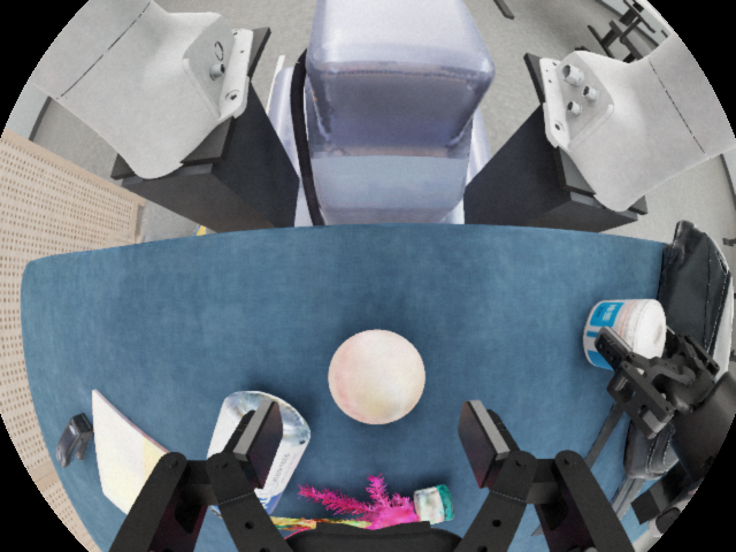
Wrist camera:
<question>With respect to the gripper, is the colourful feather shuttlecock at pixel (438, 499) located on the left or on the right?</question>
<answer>right</answer>
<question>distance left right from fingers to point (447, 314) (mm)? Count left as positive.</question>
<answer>-61</answer>
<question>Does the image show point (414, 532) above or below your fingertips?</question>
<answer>below</answer>
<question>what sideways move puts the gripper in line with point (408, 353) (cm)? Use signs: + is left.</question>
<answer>-2.3</answer>
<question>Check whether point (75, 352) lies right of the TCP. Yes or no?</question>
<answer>no</answer>
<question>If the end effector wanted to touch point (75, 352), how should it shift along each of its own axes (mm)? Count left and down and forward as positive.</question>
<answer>[378, 46, 65]</answer>
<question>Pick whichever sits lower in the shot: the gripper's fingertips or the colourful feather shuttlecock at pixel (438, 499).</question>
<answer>the colourful feather shuttlecock at pixel (438, 499)</answer>
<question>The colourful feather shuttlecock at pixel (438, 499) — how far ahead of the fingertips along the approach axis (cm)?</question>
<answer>2.4</answer>
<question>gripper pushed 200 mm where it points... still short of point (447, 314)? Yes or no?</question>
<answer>no</answer>
